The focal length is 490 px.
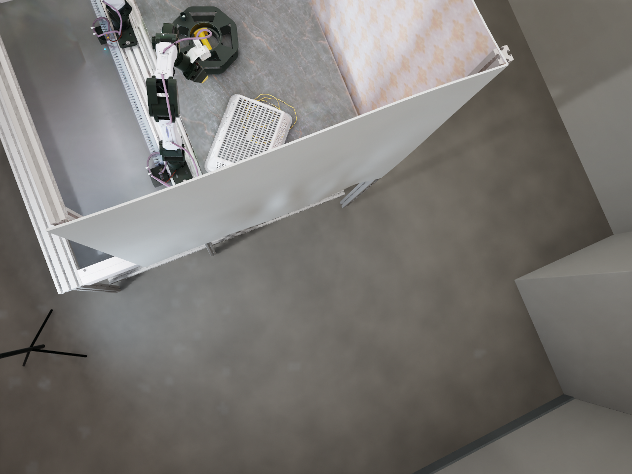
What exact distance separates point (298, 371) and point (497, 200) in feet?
5.17

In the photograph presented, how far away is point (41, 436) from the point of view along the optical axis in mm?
2402

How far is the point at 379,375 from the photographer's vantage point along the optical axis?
271.2 centimetres

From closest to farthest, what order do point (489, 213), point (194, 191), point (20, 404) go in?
point (194, 191) < point (20, 404) < point (489, 213)

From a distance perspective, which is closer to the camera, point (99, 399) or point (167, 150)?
point (167, 150)

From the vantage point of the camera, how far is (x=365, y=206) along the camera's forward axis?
2.83m

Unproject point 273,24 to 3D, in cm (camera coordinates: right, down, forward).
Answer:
(-18.2, -90.5, 207.1)

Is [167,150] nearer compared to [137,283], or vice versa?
[167,150]

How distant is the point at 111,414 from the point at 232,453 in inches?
25.47

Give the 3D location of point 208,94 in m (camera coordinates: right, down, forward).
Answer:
(-0.440, -0.583, 1.985)

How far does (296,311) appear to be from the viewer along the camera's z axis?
2.69 meters

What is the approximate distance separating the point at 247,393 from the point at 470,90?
1961 mm

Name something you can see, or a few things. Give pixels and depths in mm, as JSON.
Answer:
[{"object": "white plastic basket", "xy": [212, 156], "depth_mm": 1912}]

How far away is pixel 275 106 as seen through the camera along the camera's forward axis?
2020 millimetres

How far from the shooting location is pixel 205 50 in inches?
68.68

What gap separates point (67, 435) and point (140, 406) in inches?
14.38

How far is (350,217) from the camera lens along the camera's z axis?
2.81 metres

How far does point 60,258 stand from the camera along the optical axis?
5.949 ft
